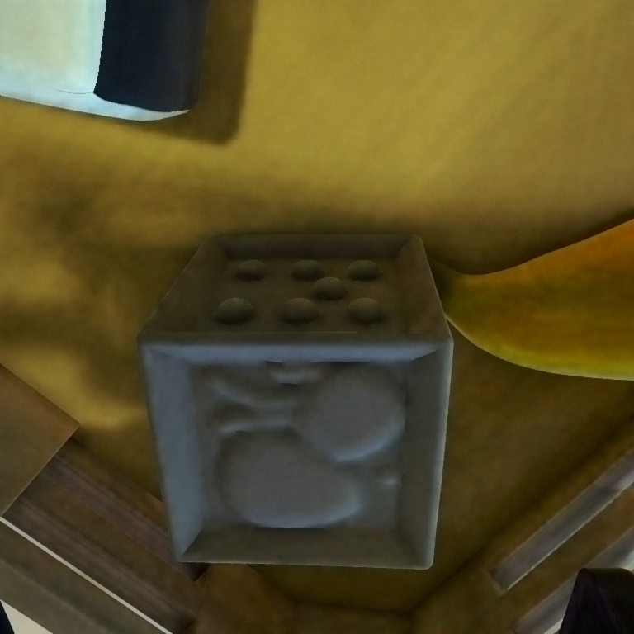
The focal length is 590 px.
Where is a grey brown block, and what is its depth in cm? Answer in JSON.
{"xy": [313, 329], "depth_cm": 10.8}
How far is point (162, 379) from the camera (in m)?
0.10
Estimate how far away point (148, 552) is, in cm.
15.8
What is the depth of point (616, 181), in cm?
15.2
